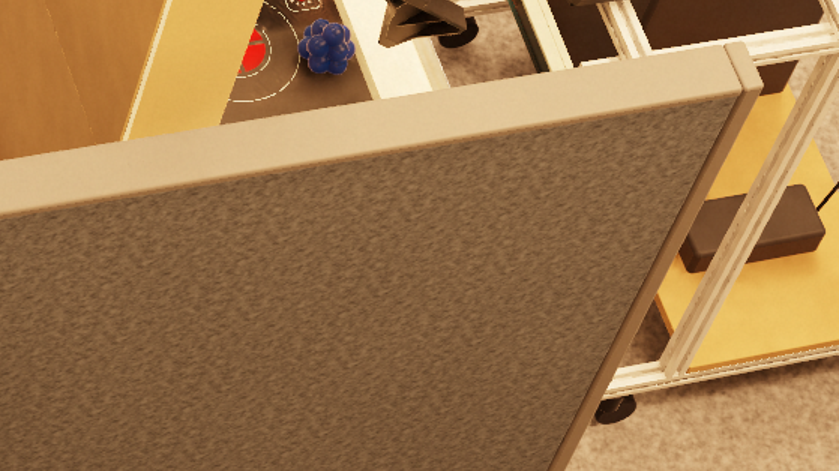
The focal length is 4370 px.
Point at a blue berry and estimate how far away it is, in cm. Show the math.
Location: (320, 53)
Endpoints: (315, 73), (337, 24)
Span in the image = √((337 - 315)² + (73 - 24)²) = 54 px
True span ≈ 4.4 cm
Distance from the camera = focal length · true span / span in the image = 4370 · 4.4 / 54 = 356.1 cm
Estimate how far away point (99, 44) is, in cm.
334.7
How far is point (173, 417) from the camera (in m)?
3.401
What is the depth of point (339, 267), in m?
3.285
